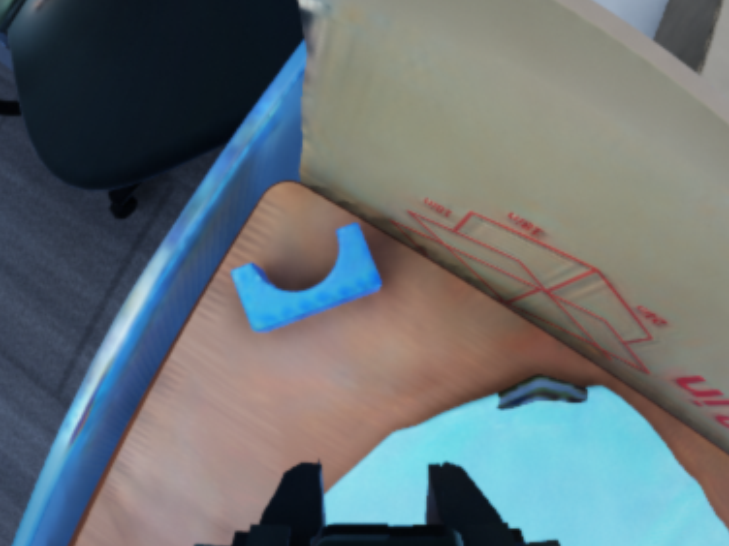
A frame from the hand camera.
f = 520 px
Seen from the camera, the blue block at (351, 268) lies at a depth of 0.222 m.
The straight-line distance between the point at (237, 508) and the blue block at (351, 268) is 0.133 m.
The 3D distance between the point at (710, 237) and the point at (189, 53) comes to 0.557 m.
The point at (477, 55) lies at roughly 0.123 m from the camera.
The point at (154, 121) is at a depth of 0.525 m.
